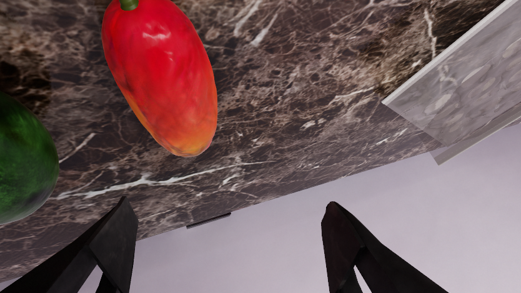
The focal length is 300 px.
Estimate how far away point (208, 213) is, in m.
0.41
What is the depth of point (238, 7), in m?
0.17
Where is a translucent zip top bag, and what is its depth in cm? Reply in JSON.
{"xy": [512, 67], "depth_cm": 28.0}
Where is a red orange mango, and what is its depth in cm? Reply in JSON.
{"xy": [162, 38], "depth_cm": 12.3}
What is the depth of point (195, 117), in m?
0.16
